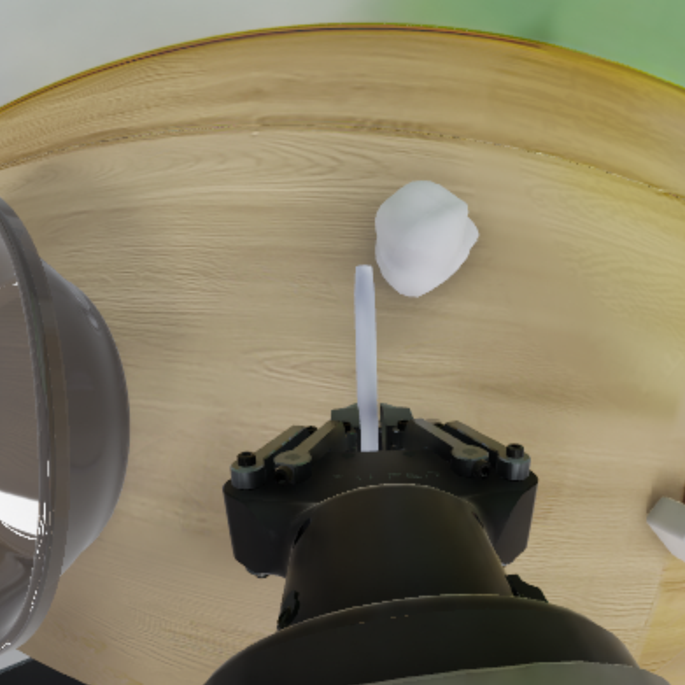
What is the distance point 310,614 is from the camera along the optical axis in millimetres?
55

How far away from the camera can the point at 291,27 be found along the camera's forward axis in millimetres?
379

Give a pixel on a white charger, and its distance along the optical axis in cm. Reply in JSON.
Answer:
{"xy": [668, 517], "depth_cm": 26.2}

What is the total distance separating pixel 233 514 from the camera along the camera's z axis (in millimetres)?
110

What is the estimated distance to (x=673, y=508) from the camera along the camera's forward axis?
264mm

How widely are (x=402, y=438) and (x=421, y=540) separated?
9.2cm

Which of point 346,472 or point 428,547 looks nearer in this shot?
point 428,547

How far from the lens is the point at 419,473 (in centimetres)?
12.0

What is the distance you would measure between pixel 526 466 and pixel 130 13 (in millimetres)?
521

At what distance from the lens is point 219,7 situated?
343 millimetres

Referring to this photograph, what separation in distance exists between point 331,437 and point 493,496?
0.059m

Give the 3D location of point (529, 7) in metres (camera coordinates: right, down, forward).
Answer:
(0.179, -0.340, 0.313)

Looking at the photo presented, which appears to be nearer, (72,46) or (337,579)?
(337,579)

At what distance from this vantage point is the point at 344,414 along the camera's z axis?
7.38 inches

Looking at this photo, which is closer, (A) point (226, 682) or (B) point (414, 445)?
(A) point (226, 682)

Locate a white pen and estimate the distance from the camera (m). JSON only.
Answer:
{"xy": [365, 326], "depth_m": 0.224}

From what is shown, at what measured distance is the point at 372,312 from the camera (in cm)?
22.6

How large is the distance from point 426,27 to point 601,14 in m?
0.182

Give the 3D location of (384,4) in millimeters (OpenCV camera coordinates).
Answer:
(39, -344, 343)
